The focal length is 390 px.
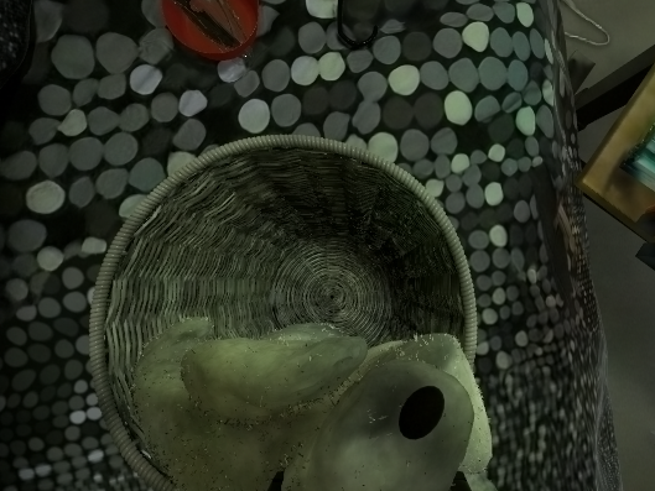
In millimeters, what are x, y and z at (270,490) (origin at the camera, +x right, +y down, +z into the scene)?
(-14, 71, 117)

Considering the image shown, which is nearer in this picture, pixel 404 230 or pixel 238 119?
pixel 404 230

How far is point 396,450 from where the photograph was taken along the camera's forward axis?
10.3cm

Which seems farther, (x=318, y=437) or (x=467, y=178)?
(x=467, y=178)

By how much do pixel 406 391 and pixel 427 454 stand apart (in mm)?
17

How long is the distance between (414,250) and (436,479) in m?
0.290

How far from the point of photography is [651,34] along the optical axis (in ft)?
4.048

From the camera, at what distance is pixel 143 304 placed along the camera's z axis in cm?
34.3

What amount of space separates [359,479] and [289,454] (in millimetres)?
46

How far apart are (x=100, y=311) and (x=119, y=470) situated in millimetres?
400

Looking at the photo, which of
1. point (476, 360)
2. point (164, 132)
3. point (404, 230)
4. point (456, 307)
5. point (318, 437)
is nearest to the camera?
point (318, 437)

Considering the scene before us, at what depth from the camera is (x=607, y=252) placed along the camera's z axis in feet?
4.097

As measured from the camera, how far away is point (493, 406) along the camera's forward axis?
1.711ft

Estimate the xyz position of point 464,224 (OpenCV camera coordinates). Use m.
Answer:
(0.201, -0.029, 0.528)

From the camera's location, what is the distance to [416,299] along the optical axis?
41.7 centimetres

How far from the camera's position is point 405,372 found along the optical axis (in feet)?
0.368

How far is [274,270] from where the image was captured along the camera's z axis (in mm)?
565
